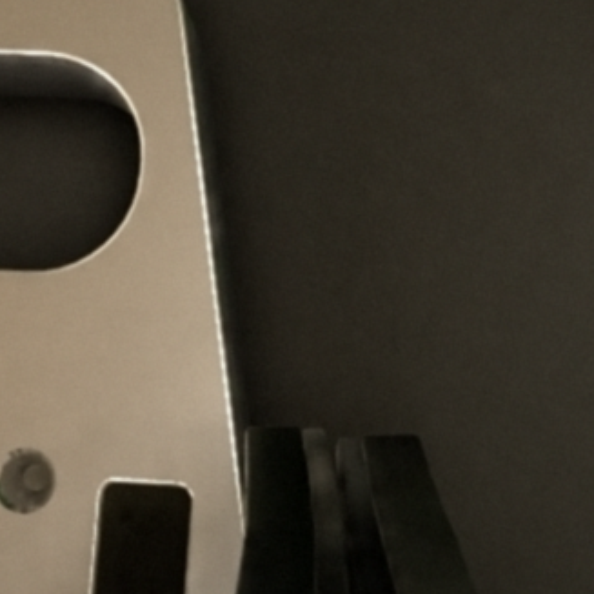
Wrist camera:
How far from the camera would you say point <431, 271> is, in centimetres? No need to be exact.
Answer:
15 cm.
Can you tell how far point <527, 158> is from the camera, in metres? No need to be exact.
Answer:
0.15 m.
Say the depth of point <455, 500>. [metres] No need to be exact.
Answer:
0.15 m.
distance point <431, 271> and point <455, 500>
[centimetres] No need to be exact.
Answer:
3 cm.
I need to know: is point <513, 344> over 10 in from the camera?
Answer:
No.
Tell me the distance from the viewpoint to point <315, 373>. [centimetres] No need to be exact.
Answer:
15 cm.
